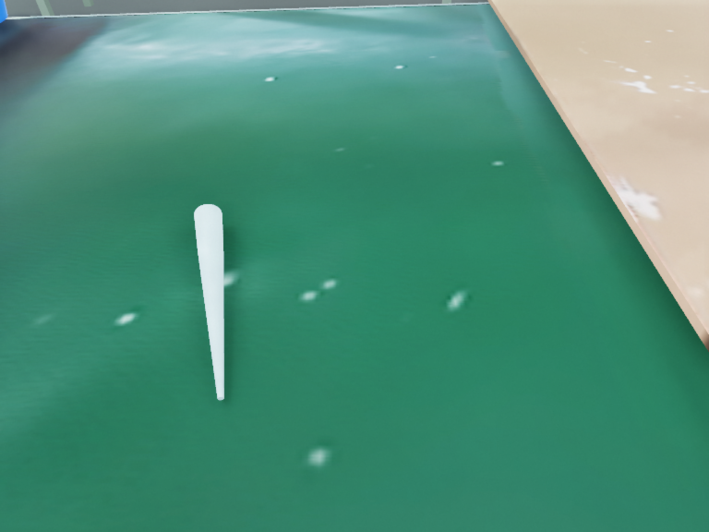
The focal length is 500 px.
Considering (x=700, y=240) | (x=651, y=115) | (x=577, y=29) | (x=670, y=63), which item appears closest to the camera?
(x=700, y=240)

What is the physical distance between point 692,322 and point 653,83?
138 millimetres

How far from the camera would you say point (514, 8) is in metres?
0.294

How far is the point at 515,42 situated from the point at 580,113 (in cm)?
8.6

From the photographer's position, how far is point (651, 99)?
0.657 ft

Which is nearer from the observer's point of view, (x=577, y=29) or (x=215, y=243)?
(x=215, y=243)

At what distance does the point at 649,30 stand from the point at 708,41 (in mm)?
28

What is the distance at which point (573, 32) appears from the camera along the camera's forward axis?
26.1 centimetres

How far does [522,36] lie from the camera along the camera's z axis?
25.9 cm

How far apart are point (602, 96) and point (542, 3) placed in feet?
0.432

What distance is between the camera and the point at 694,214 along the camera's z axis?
144mm

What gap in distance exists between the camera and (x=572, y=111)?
0.639 feet

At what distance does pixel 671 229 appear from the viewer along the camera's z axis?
0.140 metres

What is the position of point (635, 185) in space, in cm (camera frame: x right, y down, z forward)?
(8.7, -2.5, 15.6)

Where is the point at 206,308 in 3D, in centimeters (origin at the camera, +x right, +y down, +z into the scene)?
(-3.8, 1.1, 12.9)

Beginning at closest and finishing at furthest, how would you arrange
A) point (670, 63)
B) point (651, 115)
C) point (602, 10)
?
point (651, 115)
point (670, 63)
point (602, 10)

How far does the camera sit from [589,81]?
0.215 metres

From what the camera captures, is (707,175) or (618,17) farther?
(618,17)

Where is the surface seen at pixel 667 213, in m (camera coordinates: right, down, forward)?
(0.090, -0.015, 0.145)

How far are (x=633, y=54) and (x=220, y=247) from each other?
21.4 centimetres

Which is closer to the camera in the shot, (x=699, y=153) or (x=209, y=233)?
(x=209, y=233)

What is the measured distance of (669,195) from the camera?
152 mm

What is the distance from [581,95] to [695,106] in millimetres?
42
